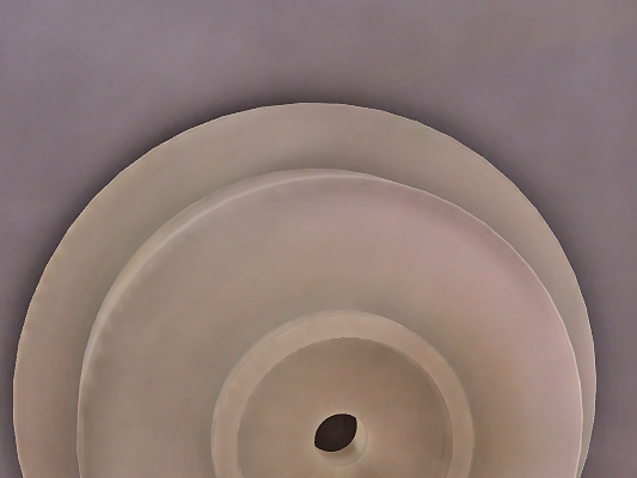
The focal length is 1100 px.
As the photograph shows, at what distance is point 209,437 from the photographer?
116 millimetres

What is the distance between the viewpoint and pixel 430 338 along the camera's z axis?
0.119 metres

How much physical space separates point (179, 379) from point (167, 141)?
2.9 centimetres

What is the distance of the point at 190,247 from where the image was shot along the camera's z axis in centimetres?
11.4

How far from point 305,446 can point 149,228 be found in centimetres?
3.2

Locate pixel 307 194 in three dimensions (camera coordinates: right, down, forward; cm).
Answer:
(-0.1, -0.5, 11.5)

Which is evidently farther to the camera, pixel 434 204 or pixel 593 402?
pixel 593 402

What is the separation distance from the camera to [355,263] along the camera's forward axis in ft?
0.384

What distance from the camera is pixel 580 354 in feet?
0.455

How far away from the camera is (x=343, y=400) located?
117 millimetres

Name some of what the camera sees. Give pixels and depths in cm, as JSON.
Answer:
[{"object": "small disc", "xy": [335, 305], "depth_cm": 11.7}]

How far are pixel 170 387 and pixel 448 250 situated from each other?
33 mm

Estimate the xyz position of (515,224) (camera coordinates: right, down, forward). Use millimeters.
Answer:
(24, -2, 136)

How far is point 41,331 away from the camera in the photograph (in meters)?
0.127

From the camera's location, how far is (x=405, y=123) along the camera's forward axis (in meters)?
0.132

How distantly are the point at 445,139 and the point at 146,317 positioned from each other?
0.043 m
